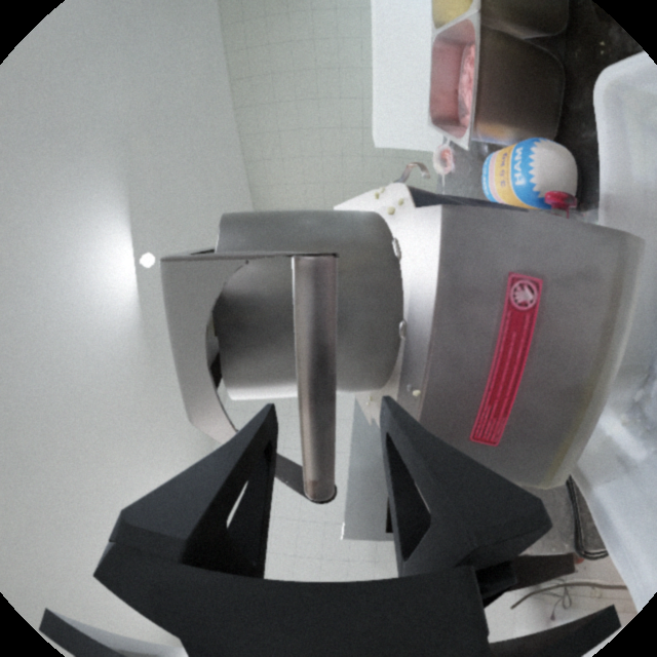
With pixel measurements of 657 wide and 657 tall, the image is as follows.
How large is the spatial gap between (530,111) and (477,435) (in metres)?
0.531

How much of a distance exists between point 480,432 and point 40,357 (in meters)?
1.997

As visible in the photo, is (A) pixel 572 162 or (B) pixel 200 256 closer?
(B) pixel 200 256

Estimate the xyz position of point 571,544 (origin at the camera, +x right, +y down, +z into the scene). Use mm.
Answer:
(412, 366, 267)

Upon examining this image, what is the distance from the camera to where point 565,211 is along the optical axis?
22.6 centimetres

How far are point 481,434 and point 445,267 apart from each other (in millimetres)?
122

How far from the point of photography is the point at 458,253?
16.1cm

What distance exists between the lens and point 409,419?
0.282ft

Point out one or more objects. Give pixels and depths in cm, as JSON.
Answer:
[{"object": "grey metal machine", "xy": [194, 318], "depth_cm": 14.5}]

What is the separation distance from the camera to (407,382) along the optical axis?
22.4 cm

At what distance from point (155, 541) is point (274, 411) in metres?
0.076

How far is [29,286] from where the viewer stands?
98.4 centimetres

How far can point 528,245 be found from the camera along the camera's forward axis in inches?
5.40

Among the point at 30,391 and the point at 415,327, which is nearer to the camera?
the point at 415,327

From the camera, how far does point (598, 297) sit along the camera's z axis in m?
0.120

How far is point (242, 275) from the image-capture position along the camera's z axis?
0.679 feet

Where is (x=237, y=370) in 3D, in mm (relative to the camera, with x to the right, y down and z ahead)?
(-73, 33, 223)

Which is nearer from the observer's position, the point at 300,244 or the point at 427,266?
the point at 427,266
